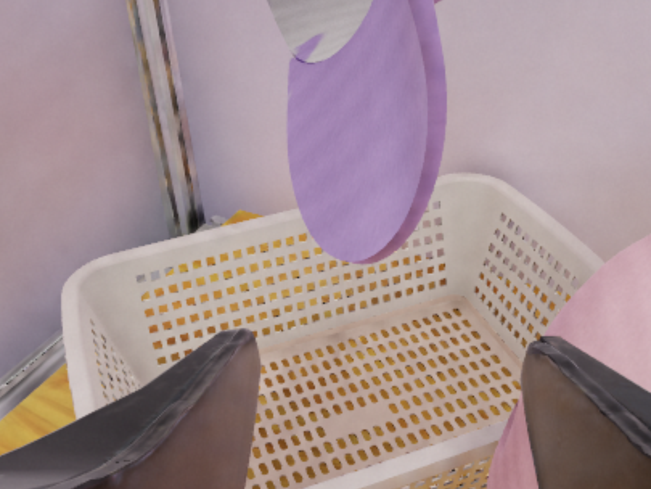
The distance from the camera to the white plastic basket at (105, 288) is 58.1 cm.
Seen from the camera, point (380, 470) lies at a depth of 40.9 cm.
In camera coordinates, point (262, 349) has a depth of 64.0 cm.
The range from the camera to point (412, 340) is 65.3 cm.
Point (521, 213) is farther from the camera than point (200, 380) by 50.2 cm.
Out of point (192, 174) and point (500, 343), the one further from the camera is point (192, 174).
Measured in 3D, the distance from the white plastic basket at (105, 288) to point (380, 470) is 26.8 cm.
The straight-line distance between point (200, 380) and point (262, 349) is 53.2 cm.
